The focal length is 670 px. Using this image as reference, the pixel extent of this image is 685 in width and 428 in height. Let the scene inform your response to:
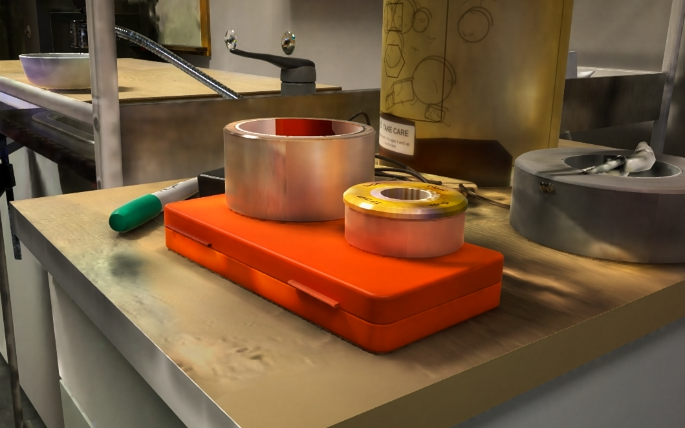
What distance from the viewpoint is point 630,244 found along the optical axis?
16.32 inches

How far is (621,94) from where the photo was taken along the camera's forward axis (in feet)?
4.025

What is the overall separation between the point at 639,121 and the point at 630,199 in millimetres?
983

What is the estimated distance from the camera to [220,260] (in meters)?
0.381

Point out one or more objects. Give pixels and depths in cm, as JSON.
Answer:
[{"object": "orange case", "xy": [382, 314], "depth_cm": 29.2}, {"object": "tape roll", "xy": [434, 229], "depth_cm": 33.2}]

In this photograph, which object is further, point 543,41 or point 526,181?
point 543,41

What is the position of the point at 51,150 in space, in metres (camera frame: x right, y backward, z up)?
(-0.357, -0.819, 0.077)

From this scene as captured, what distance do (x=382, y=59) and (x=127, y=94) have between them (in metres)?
0.770

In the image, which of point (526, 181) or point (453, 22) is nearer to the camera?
point (526, 181)

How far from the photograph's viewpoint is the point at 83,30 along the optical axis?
0.740m

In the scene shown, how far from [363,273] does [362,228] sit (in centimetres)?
3.4

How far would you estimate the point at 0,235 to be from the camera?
1.097 meters

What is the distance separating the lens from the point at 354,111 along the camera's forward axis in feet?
2.730

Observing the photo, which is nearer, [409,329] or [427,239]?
[409,329]

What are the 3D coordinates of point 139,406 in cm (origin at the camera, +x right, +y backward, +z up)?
(-12.4, -40.7, -11.8)

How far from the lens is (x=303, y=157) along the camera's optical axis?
14.98 inches

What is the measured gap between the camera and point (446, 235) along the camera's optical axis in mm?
337

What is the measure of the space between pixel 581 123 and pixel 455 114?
65.5 centimetres
